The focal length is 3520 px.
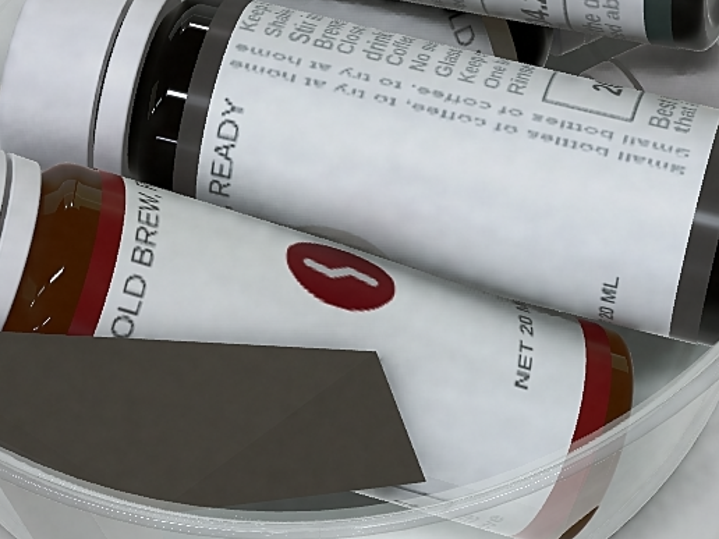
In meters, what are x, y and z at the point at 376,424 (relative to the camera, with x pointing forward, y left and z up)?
(0.348, -0.002, -0.015)

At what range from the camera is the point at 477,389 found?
35.3cm

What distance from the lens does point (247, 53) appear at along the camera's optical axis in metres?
0.357

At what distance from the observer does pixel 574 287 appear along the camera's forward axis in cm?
35.5

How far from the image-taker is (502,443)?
0.354 m

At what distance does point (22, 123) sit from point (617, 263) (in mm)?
63

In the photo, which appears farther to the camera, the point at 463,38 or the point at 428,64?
the point at 463,38

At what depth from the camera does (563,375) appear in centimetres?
35.7

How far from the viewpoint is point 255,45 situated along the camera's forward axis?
357 millimetres

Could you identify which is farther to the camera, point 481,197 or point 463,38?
point 463,38

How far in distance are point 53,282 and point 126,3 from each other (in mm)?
36

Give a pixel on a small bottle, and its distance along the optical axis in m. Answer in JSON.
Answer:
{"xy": [407, 138], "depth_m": 0.353}

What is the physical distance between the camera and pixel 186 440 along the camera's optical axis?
337 mm

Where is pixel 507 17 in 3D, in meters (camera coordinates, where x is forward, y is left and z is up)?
(0.371, -0.016, 0.027)

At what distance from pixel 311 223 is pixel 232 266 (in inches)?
0.55

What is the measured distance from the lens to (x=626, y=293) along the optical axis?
1.159 ft
